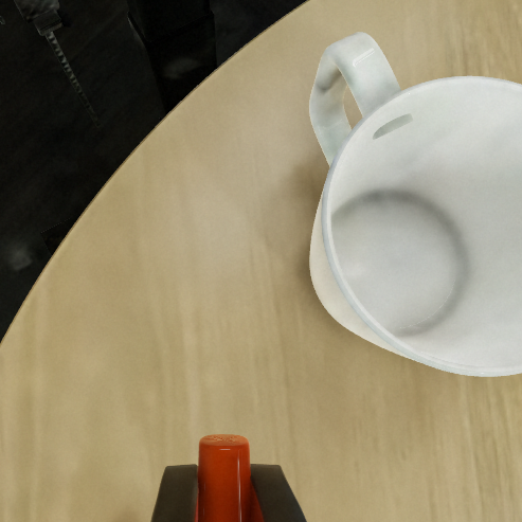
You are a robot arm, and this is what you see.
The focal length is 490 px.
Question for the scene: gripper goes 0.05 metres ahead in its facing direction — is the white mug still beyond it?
yes
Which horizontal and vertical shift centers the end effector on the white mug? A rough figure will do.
0.12 metres right, 0.08 metres up
